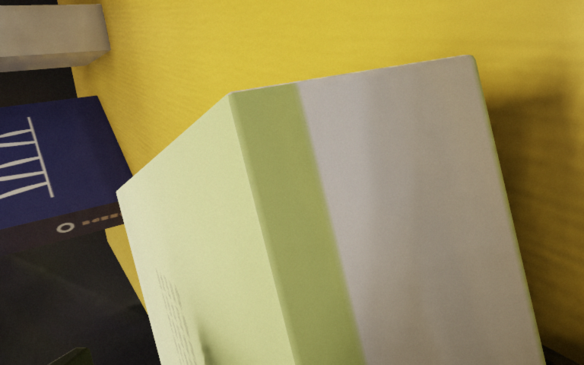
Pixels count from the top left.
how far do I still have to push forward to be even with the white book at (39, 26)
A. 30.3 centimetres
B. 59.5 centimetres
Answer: A.
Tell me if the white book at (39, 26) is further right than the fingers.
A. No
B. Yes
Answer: A.
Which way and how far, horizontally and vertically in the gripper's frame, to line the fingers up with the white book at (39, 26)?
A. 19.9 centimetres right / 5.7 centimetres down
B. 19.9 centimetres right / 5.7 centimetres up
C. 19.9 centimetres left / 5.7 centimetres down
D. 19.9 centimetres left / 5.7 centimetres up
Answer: D.
